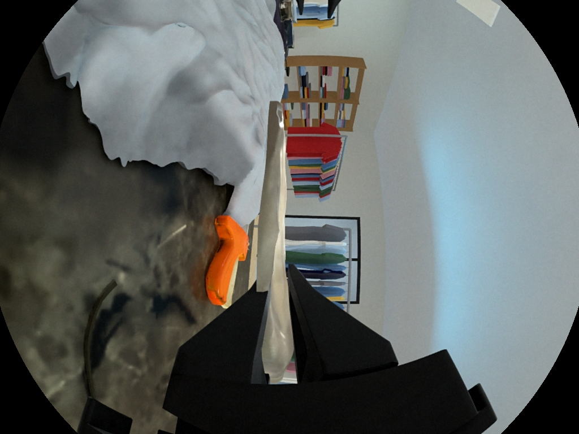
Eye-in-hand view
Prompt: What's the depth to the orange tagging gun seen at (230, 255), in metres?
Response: 0.283 m

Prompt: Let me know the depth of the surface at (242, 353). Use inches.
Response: 1.6 in

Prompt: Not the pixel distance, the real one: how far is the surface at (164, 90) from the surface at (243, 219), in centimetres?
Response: 24.4 cm

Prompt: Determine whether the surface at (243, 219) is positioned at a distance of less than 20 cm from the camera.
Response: no

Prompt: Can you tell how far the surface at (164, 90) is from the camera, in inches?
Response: 5.3 in

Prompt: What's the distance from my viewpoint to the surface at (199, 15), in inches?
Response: 5.3 in

